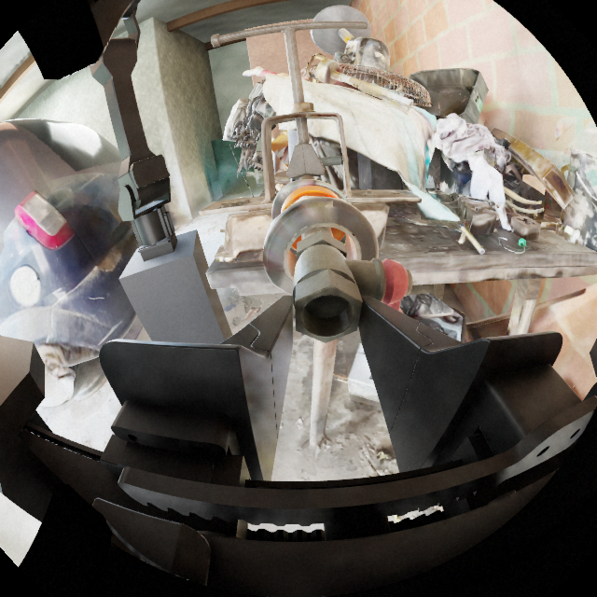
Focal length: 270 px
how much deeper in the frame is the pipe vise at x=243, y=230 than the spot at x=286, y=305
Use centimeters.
about 22.1cm
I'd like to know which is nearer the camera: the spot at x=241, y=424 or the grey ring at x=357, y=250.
the spot at x=241, y=424
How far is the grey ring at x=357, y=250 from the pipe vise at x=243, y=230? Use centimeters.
about 18.9cm
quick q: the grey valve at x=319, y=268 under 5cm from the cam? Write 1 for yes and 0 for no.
0
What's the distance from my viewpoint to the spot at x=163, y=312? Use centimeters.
about 44.0cm
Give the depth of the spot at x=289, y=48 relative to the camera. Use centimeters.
about 23.0cm
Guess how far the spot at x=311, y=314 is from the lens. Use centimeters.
about 11.8cm
